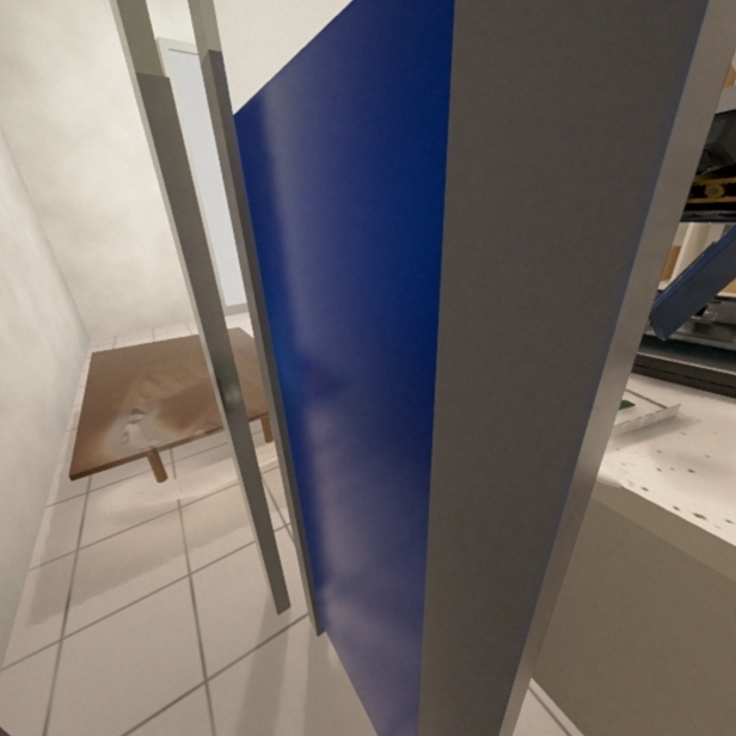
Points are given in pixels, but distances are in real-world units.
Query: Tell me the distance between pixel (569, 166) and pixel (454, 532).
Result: about 0.200m
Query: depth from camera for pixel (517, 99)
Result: about 0.112m
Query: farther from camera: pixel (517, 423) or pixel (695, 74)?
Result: pixel (517, 423)
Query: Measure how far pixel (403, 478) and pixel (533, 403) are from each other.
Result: about 0.163m
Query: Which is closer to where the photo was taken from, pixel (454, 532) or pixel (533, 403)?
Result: pixel (533, 403)
